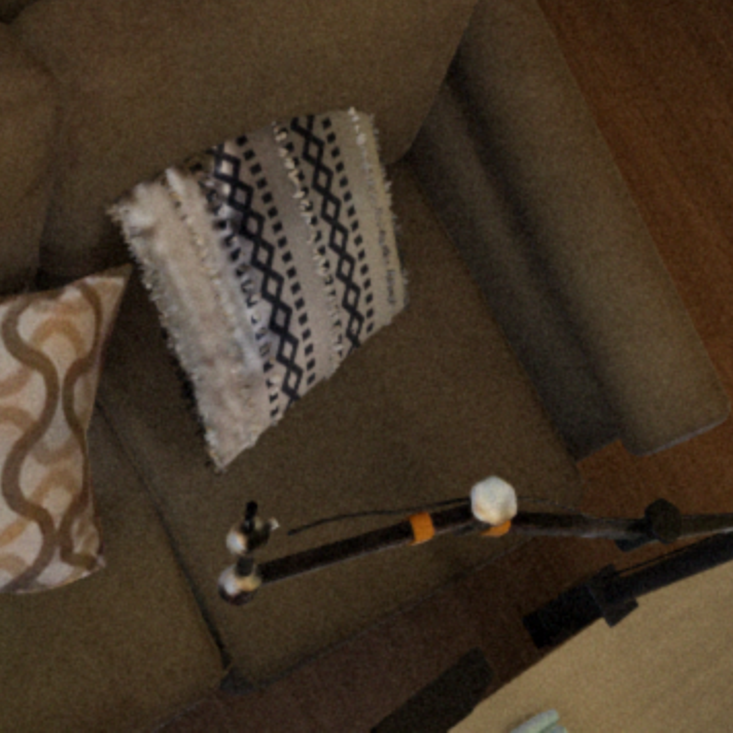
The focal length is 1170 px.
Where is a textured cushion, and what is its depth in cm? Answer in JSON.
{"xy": [295, 254], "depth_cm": 167.5}
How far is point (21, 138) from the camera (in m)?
1.353
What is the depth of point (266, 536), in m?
0.850
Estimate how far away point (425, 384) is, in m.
1.950
